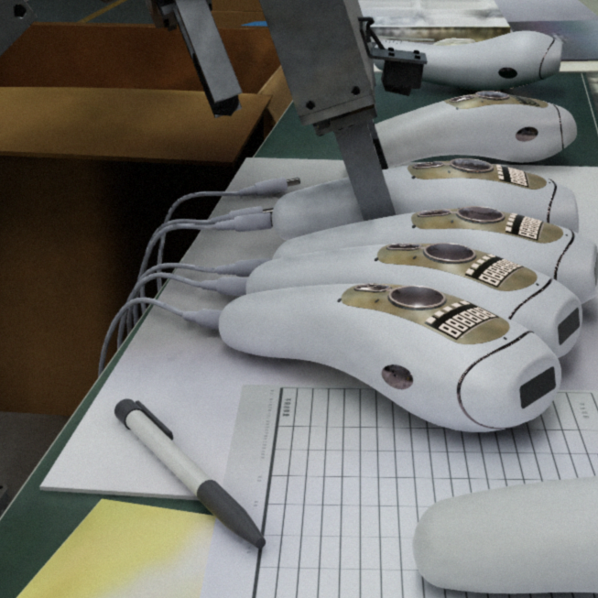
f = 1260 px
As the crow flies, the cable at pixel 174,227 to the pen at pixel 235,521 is 353 millimetres.
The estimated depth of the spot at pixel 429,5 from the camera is 1752 millimetres.
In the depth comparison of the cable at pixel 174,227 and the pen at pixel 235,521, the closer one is the pen.
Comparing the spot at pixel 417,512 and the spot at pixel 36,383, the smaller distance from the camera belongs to the spot at pixel 417,512.
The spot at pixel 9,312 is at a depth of 1332 millimetres.
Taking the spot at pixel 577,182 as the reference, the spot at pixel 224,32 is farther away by 594 millimetres.
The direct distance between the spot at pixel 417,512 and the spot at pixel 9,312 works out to 876 millimetres.
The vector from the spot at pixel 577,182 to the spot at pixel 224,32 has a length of 713 millimetres.
